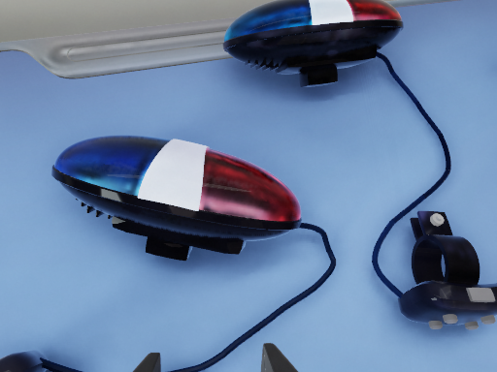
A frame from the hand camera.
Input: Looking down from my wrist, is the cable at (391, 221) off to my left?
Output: no
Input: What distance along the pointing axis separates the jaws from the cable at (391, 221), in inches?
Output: 3.5 inches
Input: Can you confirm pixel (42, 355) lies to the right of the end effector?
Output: no
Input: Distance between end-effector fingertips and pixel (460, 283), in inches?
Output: 4.7 inches
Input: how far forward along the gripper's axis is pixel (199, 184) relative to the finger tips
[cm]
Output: 4.9 centimetres
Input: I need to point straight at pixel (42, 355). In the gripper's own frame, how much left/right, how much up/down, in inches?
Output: 2.6 inches to the left, 0.9 inches down
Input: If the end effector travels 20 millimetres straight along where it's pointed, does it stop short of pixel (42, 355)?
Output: yes
